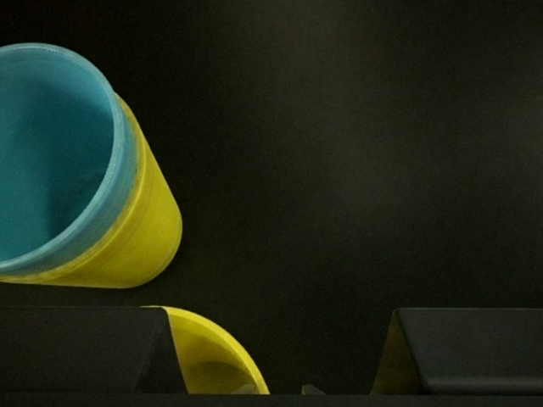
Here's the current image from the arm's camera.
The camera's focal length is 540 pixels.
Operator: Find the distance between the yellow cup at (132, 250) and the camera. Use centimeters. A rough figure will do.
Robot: Looks like 20 cm.
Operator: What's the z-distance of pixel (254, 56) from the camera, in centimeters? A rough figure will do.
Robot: It's about 29 cm away.
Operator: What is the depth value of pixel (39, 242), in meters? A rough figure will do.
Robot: Roughly 0.23 m.
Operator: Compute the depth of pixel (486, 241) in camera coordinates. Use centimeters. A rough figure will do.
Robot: Somewhere near 24 cm.
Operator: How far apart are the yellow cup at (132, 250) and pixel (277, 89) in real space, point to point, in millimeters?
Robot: 122 mm or so.
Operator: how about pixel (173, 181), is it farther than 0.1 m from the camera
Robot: yes
